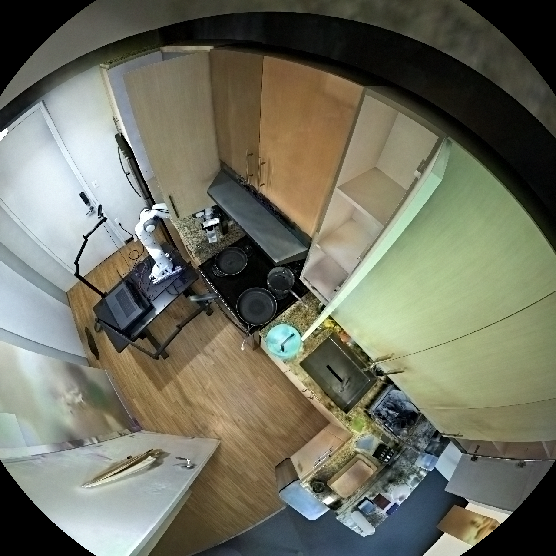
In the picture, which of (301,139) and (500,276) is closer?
(500,276)

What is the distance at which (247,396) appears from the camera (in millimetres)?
2335

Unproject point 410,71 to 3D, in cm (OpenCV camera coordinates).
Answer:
(42.8, -66.7, 43.4)

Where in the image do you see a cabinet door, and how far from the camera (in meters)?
(180, 173), 1.167 meters

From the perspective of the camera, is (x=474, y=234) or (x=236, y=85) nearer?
(x=474, y=234)

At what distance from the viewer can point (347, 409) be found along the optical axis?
1.625 metres

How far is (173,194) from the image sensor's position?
1261 millimetres

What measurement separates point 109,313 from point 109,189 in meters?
1.614

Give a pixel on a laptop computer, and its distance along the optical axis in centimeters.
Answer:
[120, 300], 175.1 centimeters

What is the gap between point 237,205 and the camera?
1190 millimetres

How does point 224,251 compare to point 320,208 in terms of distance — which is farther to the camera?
point 224,251

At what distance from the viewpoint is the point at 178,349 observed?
8.173ft

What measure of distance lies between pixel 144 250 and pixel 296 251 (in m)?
2.897

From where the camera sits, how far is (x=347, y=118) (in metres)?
0.489

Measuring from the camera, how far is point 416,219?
0.506 meters

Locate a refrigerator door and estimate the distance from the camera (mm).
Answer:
(124,150), 1505 mm

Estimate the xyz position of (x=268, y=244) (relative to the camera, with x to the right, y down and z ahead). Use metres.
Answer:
(-0.045, -0.164, 1.105)

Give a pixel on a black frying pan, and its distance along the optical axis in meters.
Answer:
[232, 264], 1.935 meters

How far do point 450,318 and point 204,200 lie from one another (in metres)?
1.517

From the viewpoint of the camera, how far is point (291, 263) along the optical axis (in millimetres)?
1778

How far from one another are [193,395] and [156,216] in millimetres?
1983
